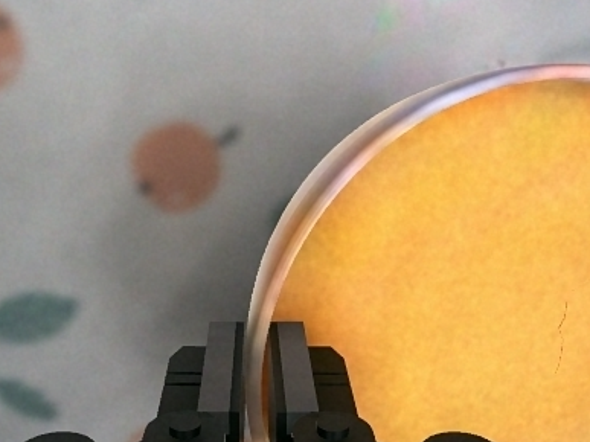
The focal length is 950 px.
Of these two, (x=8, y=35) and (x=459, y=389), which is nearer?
(x=459, y=389)

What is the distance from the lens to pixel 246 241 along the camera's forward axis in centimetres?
27.0

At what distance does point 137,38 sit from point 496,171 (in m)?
0.11

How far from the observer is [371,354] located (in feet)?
0.62

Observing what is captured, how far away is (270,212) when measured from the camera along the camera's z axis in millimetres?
270

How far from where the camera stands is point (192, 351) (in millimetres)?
176

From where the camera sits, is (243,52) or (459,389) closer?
(459,389)

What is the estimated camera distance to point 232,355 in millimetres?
166

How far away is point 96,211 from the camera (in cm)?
25.5

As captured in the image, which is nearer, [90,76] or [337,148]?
[337,148]

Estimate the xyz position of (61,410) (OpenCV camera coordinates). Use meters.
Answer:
(-0.067, 0.055, 0.271)

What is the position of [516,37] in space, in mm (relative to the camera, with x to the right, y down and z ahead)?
(63, -53, 274)

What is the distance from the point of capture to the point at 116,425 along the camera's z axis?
0.910 feet

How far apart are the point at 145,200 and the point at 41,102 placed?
3.9cm

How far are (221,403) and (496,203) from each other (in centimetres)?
7.1

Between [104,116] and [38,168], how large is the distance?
22mm

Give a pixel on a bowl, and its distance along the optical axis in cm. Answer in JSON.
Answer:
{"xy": [287, 227], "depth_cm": 17.4}

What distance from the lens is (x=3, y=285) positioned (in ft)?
0.83
